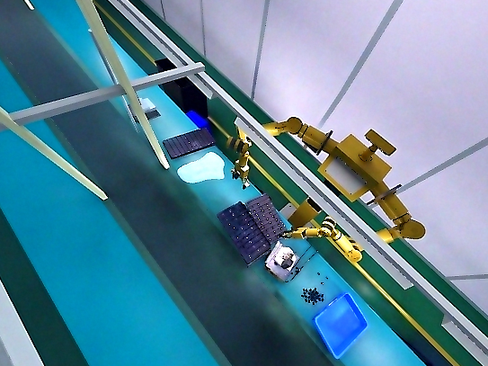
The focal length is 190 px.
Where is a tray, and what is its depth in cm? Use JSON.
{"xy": [176, 147], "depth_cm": 152.8}
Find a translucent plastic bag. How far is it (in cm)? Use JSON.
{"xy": [200, 170], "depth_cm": 147.1}
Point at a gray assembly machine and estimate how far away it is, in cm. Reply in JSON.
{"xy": [274, 265], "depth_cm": 122.8}
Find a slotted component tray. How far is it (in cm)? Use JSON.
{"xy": [263, 200], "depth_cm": 149.8}
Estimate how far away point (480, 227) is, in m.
1.81
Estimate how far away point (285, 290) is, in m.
1.25
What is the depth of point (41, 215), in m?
1.14
